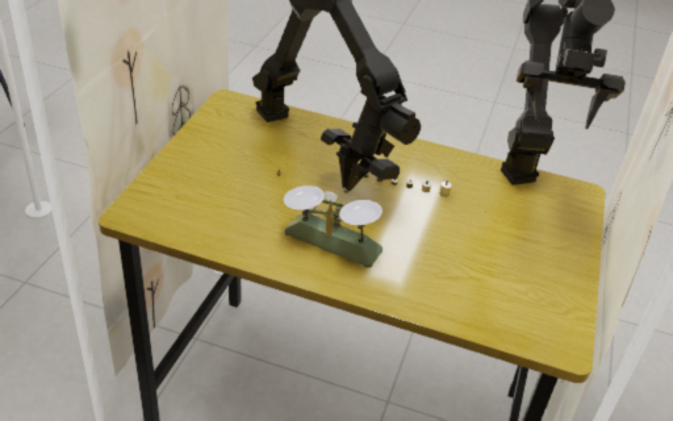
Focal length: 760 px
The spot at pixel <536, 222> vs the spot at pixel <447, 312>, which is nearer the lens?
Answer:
spot at pixel <447, 312>
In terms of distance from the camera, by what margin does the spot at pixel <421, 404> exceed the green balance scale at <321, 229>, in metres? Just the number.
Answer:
0.63
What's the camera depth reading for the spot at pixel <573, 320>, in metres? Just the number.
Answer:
1.41
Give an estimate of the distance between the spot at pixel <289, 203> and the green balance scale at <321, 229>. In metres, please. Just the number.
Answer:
0.08
